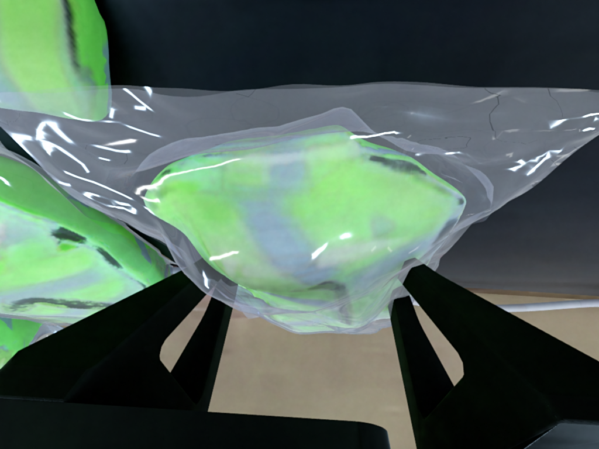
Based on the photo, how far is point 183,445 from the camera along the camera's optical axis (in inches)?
1.38

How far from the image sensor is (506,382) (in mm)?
44

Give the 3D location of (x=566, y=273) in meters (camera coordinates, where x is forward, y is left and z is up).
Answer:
(0.184, -0.205, -0.038)

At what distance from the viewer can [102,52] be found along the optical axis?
5.5 centimetres

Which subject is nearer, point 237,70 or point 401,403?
point 237,70

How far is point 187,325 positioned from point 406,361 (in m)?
0.20

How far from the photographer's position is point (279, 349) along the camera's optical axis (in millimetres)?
216

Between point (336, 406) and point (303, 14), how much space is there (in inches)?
9.95

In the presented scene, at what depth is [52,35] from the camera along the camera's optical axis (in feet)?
0.15

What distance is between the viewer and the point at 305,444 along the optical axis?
34 millimetres

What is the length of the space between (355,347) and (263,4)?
24.0cm

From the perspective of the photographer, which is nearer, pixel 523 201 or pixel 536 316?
pixel 523 201

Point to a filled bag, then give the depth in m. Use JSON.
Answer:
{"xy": [307, 238], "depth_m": 0.052}

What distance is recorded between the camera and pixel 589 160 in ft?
0.28

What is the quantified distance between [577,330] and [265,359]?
0.30m

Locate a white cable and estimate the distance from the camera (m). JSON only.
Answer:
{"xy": [591, 301], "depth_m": 0.194}

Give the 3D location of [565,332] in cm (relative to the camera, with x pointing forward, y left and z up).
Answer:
(23.2, -25.8, -10.5)

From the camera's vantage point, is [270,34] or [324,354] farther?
[324,354]

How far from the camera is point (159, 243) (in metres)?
0.17
